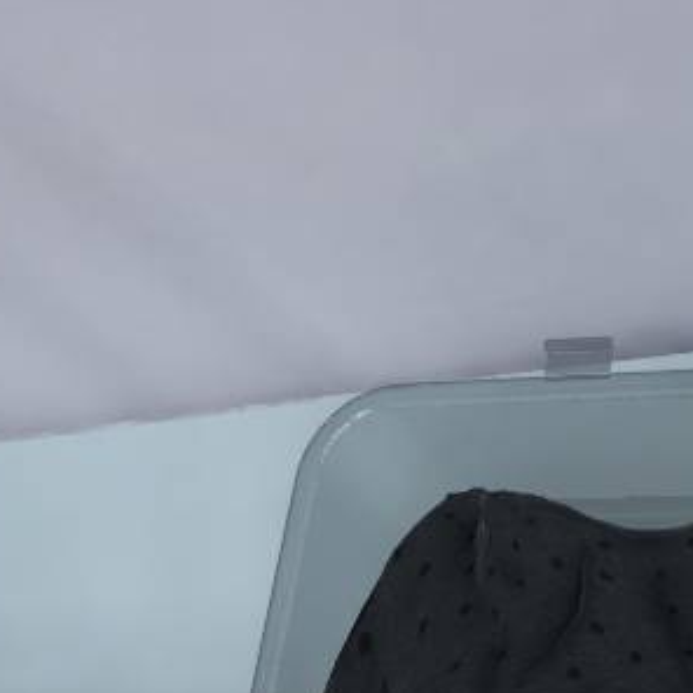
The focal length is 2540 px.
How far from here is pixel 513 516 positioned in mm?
1001

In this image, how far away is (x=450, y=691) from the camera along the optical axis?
97.3 centimetres

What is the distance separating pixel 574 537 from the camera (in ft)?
3.203

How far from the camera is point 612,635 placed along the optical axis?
0.954 meters

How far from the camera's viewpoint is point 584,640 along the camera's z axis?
958 mm

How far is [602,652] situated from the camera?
95.2 cm

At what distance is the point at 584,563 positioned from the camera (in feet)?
3.199

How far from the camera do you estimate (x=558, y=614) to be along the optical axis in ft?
3.197
